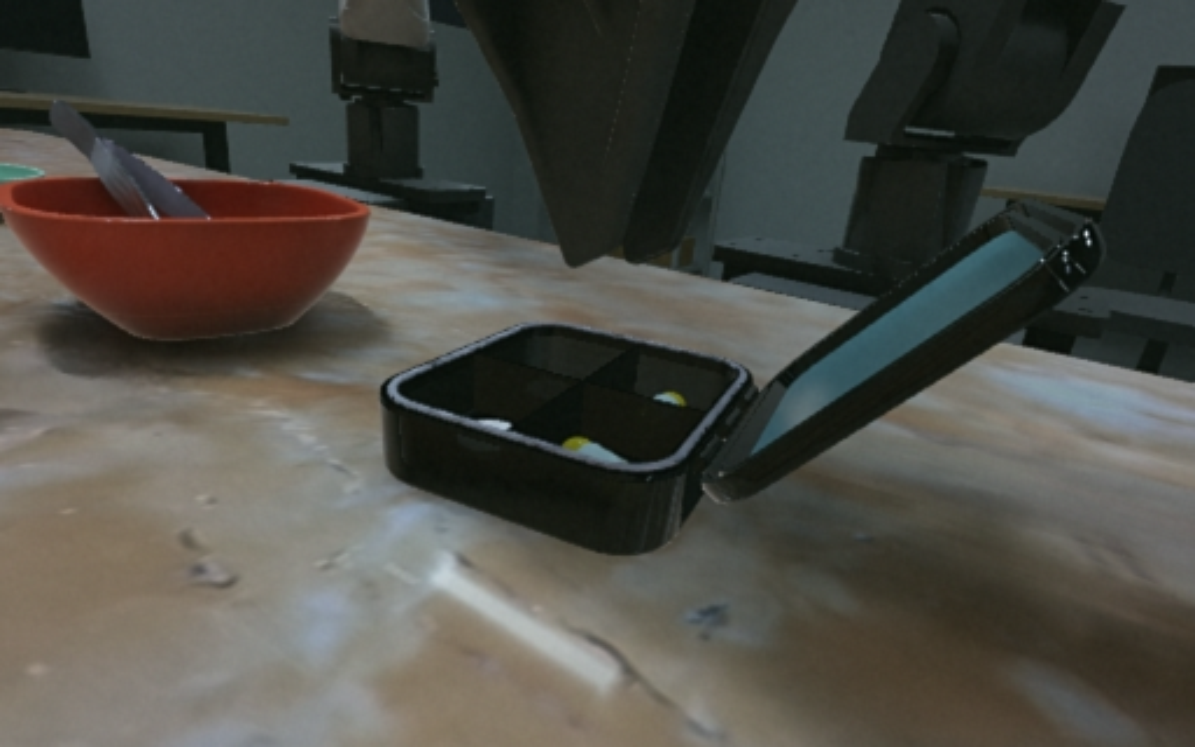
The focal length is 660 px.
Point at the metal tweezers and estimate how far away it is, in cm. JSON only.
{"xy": [127, 176], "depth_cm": 20.7}
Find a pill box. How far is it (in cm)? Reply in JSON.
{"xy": [481, 461], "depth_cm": 11.9}
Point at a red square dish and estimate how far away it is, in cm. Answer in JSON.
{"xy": [234, 269], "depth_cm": 17.8}
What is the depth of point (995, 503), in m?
0.15
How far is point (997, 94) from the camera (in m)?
0.30
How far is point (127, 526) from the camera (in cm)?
11.0
